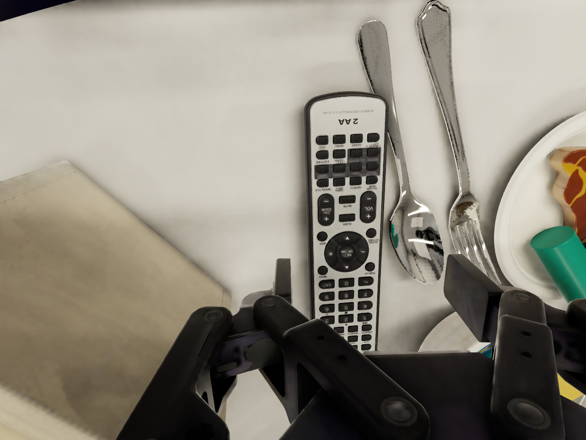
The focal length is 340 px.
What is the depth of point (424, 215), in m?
0.251
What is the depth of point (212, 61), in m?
0.203
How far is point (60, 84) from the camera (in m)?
0.196
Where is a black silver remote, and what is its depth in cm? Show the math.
Pixel: (337, 237)
Endpoints: (306, 222), (383, 222)
Size in the image = 383 - 306 = 77 px
Real size ~ 5.1 cm
Distance from the camera = focal length * real size / size in the image = 340 * 5.1 / 77 = 22.5 cm
